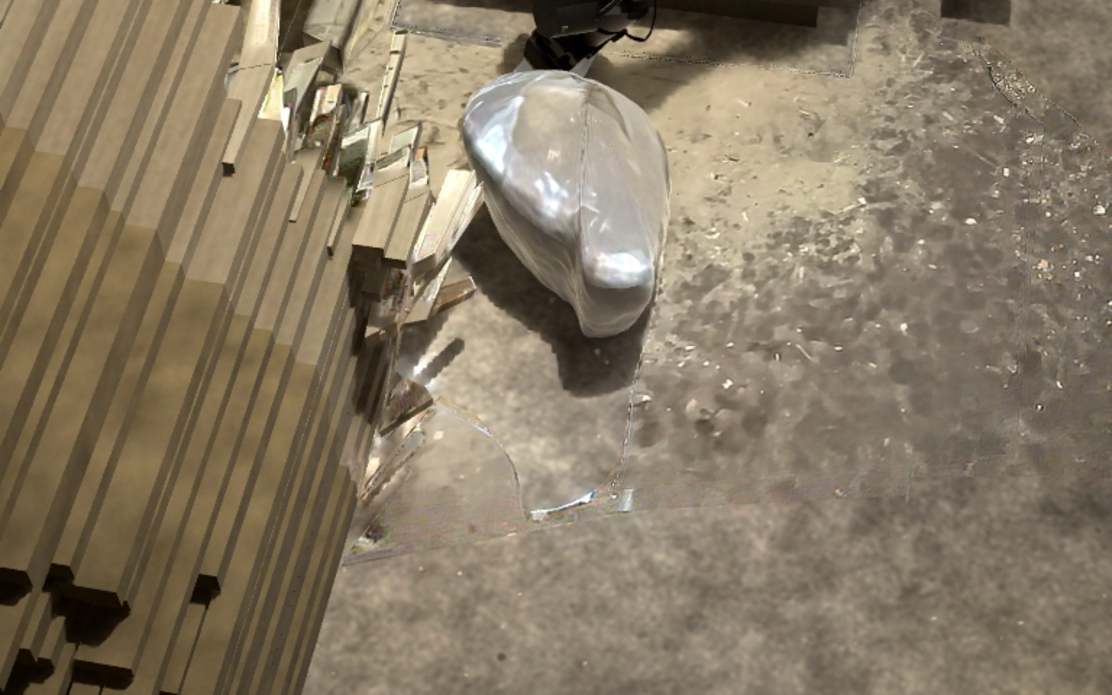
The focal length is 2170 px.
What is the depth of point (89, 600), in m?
1.874
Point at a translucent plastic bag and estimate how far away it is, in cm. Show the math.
Position in the image: (545, 188)
Opposite edges: (498, 231), (668, 158)
Span in pixels = √((668 - 498)² + (231 - 158)²) = 185 px
Real span ≈ 20.9 cm
Distance from the camera = focal length · real span / span in pixels = 2170 · 20.9 / 185 = 245.2 cm
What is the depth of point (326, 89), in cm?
224.4
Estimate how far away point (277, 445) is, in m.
2.066
